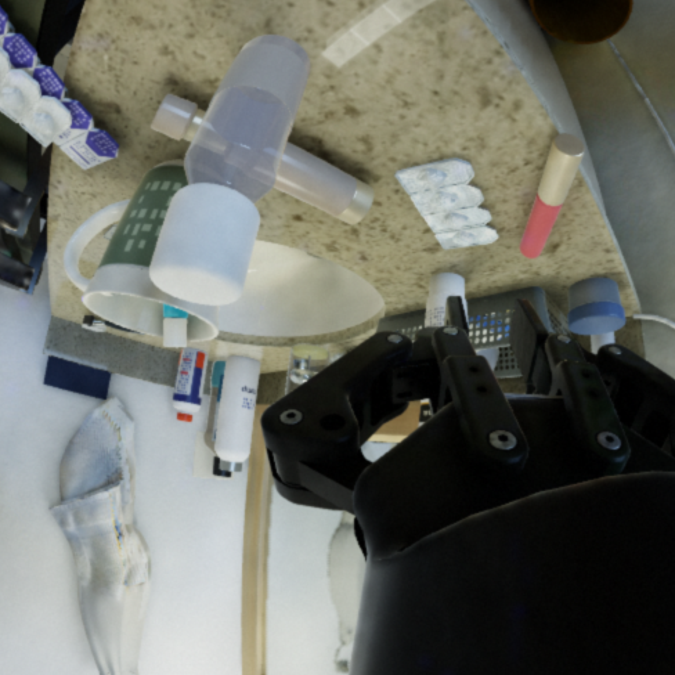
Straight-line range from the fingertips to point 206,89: 18.4 centimetres.
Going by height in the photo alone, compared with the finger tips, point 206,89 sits higher.
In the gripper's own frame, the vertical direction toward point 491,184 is up.
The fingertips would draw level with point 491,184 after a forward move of 9.0 centimetres.
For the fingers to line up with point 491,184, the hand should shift 1.3 centimetres to the right.
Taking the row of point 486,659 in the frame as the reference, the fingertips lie above it.
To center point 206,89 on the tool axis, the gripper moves 14.2 centimetres to the left and 11.3 centimetres up.
